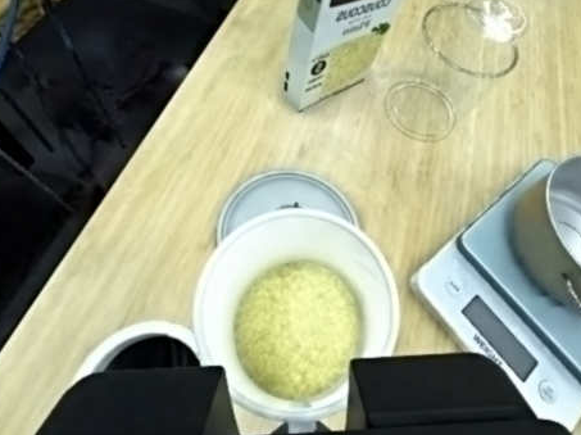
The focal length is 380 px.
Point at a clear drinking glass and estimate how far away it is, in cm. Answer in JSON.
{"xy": [455, 75], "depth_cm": 30.3}
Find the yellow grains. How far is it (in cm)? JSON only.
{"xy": [282, 353], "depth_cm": 17.3}
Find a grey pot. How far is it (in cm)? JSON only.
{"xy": [571, 241], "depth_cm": 32.8}
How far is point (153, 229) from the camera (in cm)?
29.8
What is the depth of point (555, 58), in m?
0.495
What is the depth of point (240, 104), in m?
0.369
